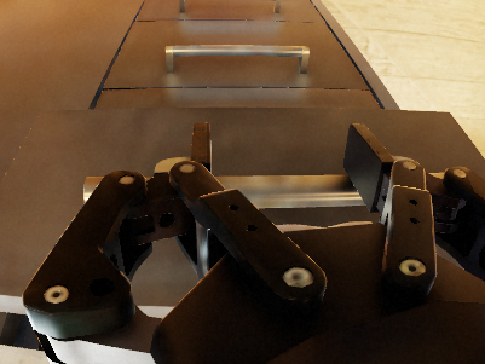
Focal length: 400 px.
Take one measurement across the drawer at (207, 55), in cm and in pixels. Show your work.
Real size ≈ 31.1 cm
Opposite edges: (118, 55), (346, 55)
Apparent size = 346 − 118 = 228 px
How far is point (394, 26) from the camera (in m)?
0.96
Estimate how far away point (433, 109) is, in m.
1.13
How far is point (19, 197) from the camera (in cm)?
20.3
